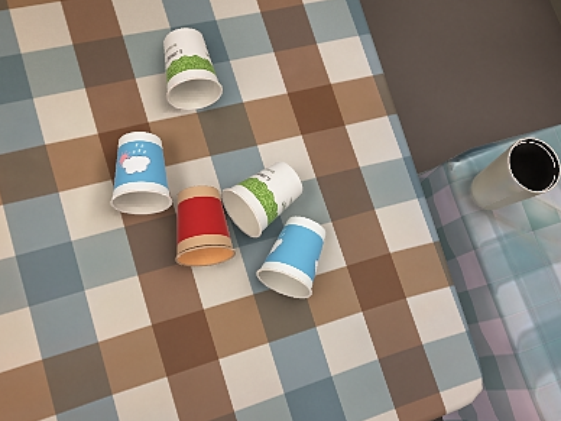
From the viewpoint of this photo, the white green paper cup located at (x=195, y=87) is 81.4 centimeters away.
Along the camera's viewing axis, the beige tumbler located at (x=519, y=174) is 91.4 centimeters out.
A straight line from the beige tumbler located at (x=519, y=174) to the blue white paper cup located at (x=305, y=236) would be 38.7 centimeters long.
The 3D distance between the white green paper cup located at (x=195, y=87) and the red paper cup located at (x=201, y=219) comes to 20.4 centimeters.
